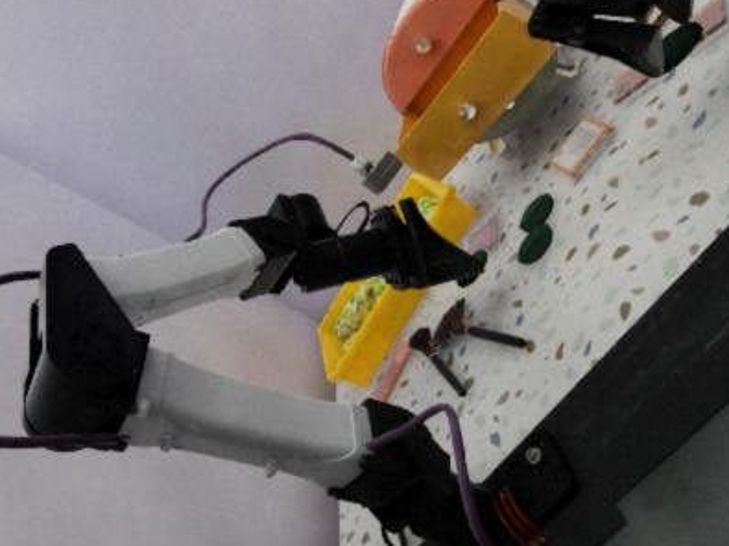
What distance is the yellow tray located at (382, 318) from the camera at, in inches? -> Around 34.8 inches
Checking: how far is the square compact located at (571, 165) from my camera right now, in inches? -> Around 26.5 inches
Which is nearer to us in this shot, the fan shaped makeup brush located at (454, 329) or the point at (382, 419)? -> The point at (382, 419)
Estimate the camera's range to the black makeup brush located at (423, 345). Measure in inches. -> Around 30.5 inches
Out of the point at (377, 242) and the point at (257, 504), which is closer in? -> The point at (377, 242)
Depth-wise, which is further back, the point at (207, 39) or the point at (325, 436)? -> The point at (207, 39)
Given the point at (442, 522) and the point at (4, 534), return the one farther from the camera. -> The point at (4, 534)
